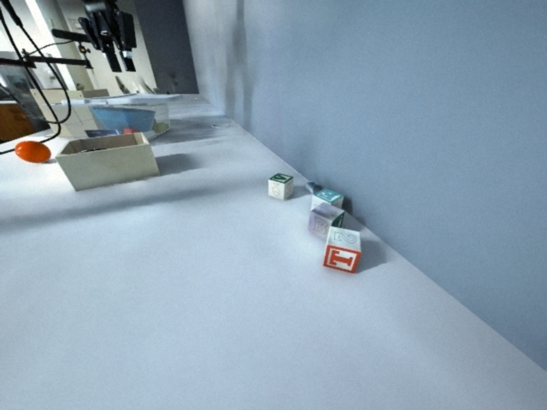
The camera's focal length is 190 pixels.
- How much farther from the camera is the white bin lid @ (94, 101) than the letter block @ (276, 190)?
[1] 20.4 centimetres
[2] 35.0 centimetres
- 1
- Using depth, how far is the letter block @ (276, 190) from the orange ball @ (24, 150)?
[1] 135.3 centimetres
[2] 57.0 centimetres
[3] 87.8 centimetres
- 2
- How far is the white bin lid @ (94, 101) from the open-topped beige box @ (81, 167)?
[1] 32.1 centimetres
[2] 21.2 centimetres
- 1
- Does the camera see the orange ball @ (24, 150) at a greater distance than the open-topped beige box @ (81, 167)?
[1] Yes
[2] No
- 1
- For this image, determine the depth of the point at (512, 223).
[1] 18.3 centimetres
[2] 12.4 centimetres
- 2
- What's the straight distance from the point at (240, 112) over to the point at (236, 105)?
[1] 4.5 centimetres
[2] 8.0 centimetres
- 2
